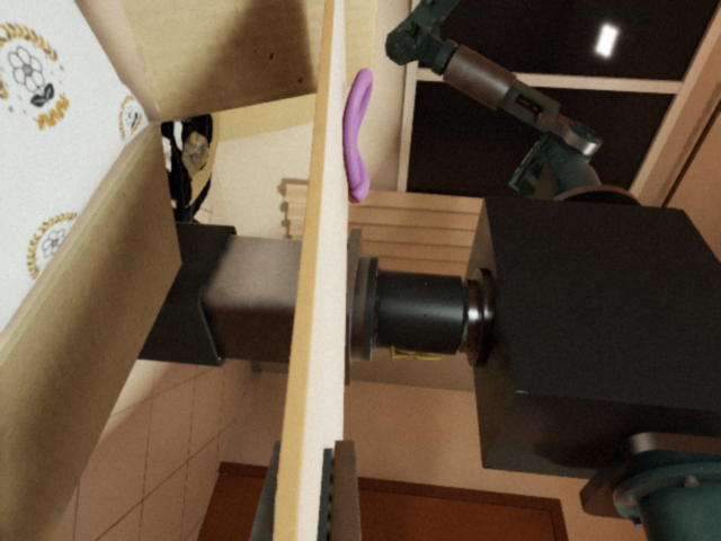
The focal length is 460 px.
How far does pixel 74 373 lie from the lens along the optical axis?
0.667 ft

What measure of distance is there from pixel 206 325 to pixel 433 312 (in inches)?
10.46

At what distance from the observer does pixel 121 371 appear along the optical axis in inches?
10.14

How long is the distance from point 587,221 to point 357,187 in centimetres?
49.5

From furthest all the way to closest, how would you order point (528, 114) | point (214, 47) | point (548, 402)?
point (528, 114) → point (548, 402) → point (214, 47)

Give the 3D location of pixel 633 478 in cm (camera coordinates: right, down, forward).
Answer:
(24.5, 18.7, 41.1)

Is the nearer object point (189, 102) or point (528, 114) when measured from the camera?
point (189, 102)

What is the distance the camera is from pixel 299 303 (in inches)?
2.91

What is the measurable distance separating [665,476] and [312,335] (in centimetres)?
44.7

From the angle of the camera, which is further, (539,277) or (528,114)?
(528,114)

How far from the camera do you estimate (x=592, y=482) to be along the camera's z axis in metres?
0.453

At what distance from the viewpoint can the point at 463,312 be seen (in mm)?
538

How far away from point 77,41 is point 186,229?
40.8cm

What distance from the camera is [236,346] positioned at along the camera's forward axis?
22.39 inches

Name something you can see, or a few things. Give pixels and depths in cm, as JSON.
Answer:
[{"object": "flat rectangular board", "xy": [314, 417], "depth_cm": 7.6}, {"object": "purple loop band", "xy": [358, 180], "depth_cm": 20.0}]

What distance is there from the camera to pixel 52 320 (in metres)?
0.175

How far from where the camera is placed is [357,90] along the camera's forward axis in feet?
0.611

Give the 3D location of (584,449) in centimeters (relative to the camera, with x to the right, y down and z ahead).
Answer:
(22.8, 18.2, 46.7)
